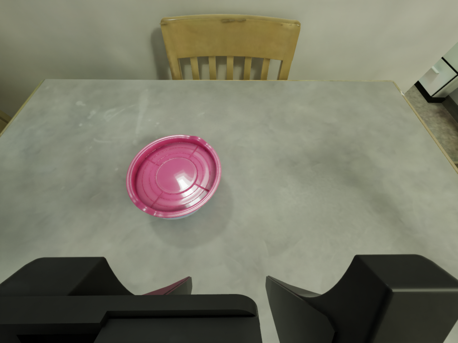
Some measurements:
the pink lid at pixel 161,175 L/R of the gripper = left
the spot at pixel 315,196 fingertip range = 33.2 centimeters
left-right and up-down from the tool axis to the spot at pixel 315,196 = right 20.3 centimeters, down 5.8 centimeters
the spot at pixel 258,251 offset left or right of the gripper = right 6.0 centimeters
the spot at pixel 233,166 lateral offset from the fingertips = right 1.4 centimeters
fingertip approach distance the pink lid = 21.9 centimeters
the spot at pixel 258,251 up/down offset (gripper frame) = down 13.5 centimeters
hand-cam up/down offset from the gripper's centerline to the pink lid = up 1.0 centimeters
